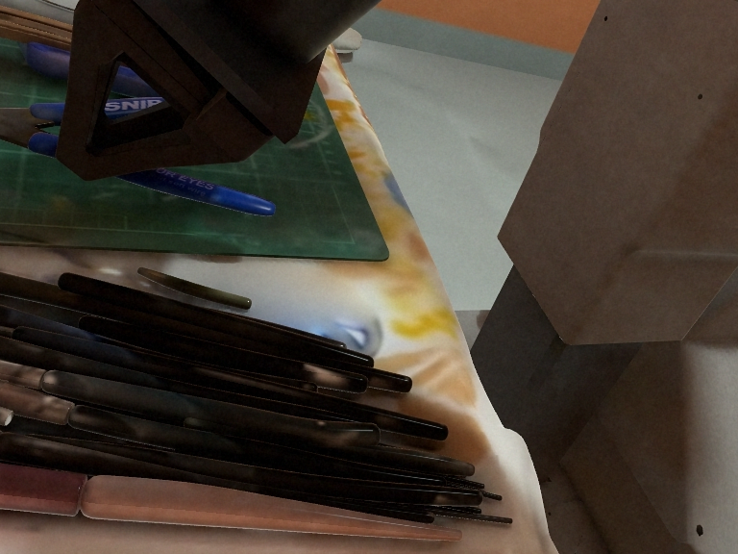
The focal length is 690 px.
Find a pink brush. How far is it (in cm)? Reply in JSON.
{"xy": [234, 509], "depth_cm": 20.2}
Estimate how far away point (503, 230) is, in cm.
72.9
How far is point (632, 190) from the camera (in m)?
0.561
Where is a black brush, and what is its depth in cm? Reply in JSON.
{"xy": [183, 315], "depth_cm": 24.9}
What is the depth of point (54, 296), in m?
0.242
